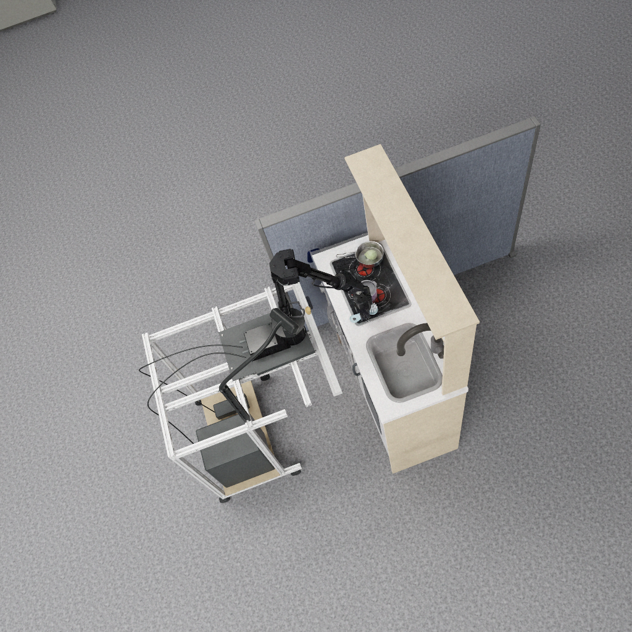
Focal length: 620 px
Checking the spot at (537, 303) against the spot at (468, 155), the one with less depth is the spot at (468, 155).
The spot at (181, 524) lies at roughly 2.43 m from the camera.
The silver metal pot at pixel (376, 261) sits 2.08 m from the camera.
